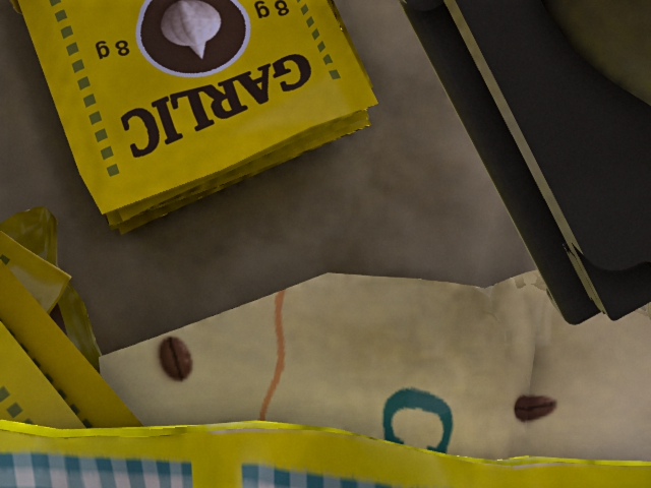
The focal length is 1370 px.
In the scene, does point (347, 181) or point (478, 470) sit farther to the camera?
point (347, 181)

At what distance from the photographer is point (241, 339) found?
11.44 inches

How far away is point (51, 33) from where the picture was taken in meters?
0.305

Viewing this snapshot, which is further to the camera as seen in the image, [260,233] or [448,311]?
[260,233]

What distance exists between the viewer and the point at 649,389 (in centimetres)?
31.4

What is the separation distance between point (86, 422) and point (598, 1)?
16.6 centimetres

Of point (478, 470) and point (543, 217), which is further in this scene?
point (478, 470)

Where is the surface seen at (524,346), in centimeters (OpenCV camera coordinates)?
(4.6, 2.3, 31.5)

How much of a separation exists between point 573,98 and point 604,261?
2.1cm

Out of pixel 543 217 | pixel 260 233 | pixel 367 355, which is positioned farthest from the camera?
pixel 260 233

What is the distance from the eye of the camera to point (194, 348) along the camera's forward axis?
0.949 ft

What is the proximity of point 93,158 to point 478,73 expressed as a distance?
0.454ft

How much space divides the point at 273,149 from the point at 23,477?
0.116 metres

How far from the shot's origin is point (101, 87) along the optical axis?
0.989 feet

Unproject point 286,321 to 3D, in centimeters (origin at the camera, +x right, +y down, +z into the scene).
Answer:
(-0.8, 1.7, 29.2)

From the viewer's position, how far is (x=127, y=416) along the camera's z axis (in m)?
0.268

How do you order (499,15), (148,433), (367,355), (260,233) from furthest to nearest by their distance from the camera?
1. (260,233)
2. (367,355)
3. (148,433)
4. (499,15)

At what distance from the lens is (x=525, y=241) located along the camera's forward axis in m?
0.189

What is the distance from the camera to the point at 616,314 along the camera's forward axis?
17.3 cm

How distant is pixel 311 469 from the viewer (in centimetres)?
26.2

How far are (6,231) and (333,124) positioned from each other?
82mm

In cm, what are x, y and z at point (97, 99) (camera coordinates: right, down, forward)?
(-5.0, -3.2, 30.1)

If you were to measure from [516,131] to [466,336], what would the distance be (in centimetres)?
14.7
